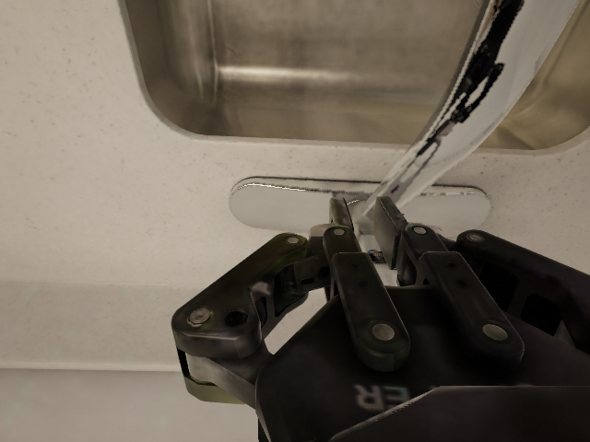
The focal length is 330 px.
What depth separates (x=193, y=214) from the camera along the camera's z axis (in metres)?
0.335

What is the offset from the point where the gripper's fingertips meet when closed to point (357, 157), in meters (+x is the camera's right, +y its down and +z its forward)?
(0.022, -0.052, 0.120)

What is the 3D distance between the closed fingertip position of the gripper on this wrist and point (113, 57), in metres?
0.210

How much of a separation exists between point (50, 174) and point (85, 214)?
49mm

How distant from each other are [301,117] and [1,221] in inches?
13.05

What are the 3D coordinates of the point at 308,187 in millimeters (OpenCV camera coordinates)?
(12, -31, 299)

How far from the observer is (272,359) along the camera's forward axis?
0.259 ft

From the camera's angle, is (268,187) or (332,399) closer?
(332,399)

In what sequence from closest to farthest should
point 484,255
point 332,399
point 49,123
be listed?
point 332,399 → point 484,255 → point 49,123

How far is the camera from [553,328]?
0.350ft

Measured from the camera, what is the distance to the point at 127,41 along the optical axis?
9.11 inches

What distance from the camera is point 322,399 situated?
0.221 ft

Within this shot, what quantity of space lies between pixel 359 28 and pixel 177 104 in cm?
21.1

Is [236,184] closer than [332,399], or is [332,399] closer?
[332,399]

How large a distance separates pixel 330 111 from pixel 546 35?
0.284 metres

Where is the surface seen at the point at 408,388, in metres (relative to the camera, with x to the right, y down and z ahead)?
(0.024, 0.035, 0.069)

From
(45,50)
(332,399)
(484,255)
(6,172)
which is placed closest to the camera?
(332,399)

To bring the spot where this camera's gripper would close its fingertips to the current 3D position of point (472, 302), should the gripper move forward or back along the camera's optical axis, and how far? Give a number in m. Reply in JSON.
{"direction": "back", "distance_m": 0.089}

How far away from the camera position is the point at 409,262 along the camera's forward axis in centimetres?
13.0

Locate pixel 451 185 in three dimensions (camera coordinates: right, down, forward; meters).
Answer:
(0.148, -0.034, 0.313)

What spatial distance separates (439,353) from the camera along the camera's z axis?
0.255 feet

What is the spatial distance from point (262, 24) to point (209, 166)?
0.177m

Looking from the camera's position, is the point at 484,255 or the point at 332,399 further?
the point at 484,255

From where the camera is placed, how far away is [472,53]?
0.105 metres

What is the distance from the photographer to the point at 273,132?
32.3 centimetres

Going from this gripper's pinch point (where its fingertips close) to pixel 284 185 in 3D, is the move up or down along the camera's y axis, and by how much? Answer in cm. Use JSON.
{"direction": "up", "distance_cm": 2.8}

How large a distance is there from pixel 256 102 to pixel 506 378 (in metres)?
0.362
